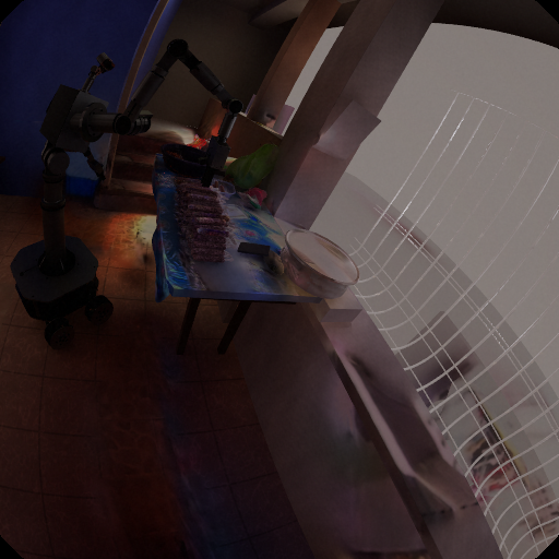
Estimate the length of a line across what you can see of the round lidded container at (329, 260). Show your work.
True span ≈ 32.6 cm
Edges: (286, 232), (358, 280)
Span in the image = √((358 - 286)² + (280 - 232)²) = 87 px
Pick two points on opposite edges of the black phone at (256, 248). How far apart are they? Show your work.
True span ≈ 11.7 cm
Edges: (238, 246), (269, 251)
Span in the image = √((269 - 238)² + (251 - 246)²) = 31 px
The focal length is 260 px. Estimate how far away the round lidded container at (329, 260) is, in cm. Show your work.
Depth = focal length · true span / span in the image = 260 · 32.6 / 87 = 97.4 cm
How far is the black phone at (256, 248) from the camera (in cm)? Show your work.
Depth = focal length · true span / span in the image = 260 · 11.7 / 31 = 98.1 cm
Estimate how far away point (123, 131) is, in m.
0.69
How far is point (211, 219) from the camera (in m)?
0.81
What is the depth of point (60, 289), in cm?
103.3
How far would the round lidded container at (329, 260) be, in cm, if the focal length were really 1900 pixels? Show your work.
Depth = focal length · true span / span in the image = 1900 · 32.6 / 87 = 712.0 cm
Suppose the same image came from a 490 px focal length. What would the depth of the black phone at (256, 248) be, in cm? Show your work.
Depth = focal length · true span / span in the image = 490 · 11.7 / 31 = 184.9 cm
